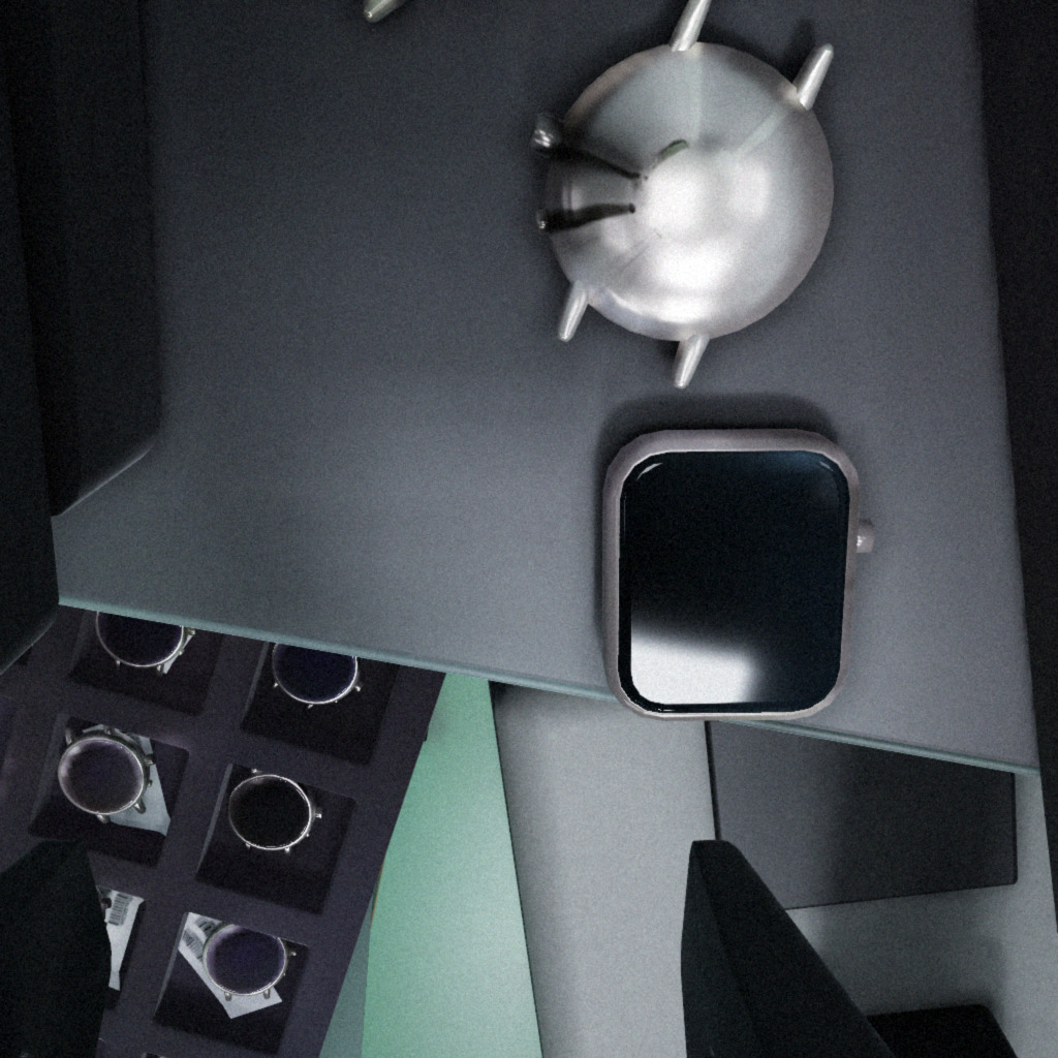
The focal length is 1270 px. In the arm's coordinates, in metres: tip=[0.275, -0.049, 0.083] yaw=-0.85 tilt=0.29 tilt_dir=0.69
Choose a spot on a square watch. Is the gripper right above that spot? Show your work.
Square watch: at (680, 607)
Where the gripper would land: (454, 546)
Offset right in the picture ≈ 0.033 m
Offset up in the picture ≈ -0.006 m
Picture right, in the arm's axes = (cos(yaw), sin(yaw)) = (cos(-0.85), sin(-0.85)) = (0.660, -0.751)
Picture up, in the arm's axes = (-sin(yaw), cos(yaw)) = (0.751, 0.660)
Move = offset right × picture right + offset up × picture up = 0.033 × (0.660, -0.751) + (-0.006) × (0.751, 0.660) = (0.017, -0.029) m
Goal = tip + move = (0.275, -0.049) + (0.017, -0.029) = (0.292, -0.078) m
Distance to move = √(0.017² + (-0.029)²) = 0.034 m
Lined up (within 0.02 m)? 0.034 ≥ 0.02, so no
